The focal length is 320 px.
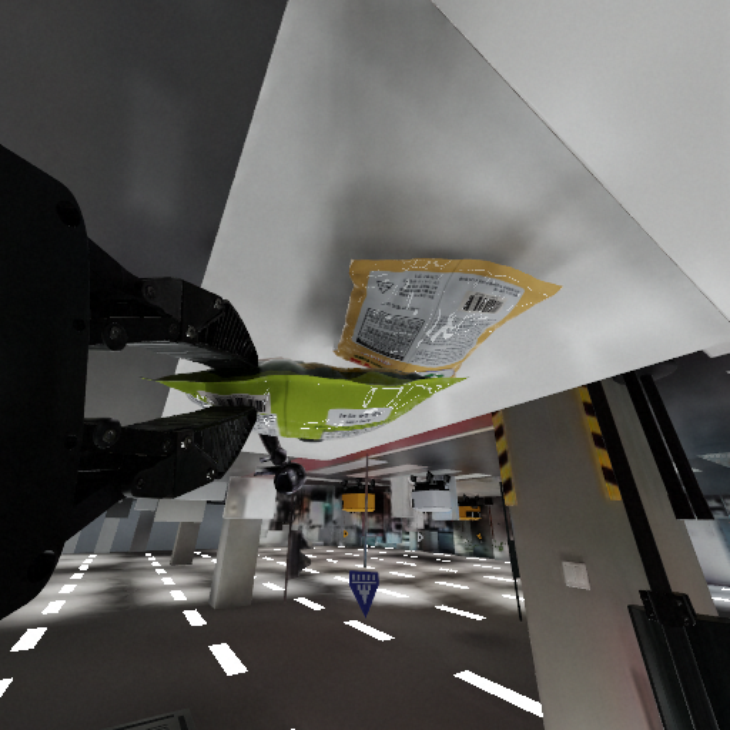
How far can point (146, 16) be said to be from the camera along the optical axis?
0.667 metres

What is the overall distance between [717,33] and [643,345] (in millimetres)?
399

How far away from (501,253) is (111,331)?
290mm

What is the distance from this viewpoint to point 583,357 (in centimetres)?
46.5

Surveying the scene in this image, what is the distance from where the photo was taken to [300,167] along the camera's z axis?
0.221m

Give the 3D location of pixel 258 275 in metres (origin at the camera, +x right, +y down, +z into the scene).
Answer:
(-0.105, -0.088, 0.319)

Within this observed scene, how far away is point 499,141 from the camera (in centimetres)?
20.5

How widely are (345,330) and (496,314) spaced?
149 millimetres

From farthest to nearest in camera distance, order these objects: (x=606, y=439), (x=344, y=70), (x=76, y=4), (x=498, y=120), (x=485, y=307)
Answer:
(x=606, y=439) > (x=76, y=4) > (x=485, y=307) > (x=498, y=120) > (x=344, y=70)

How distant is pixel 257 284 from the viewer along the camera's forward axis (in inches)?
13.03

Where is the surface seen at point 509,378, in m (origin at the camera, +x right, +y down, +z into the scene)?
(0.239, 0.022, 0.536)

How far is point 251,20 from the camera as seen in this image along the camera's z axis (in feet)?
2.200

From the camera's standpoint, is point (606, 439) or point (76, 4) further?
point (606, 439)

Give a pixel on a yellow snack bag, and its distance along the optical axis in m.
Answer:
[425, 318], 0.285 m

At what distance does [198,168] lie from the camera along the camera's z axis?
95.7 centimetres

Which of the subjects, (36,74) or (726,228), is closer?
(726,228)

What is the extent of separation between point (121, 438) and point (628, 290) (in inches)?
16.76

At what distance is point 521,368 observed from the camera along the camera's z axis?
1.645 feet

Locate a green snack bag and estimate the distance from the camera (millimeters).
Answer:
(344,405), 197 millimeters
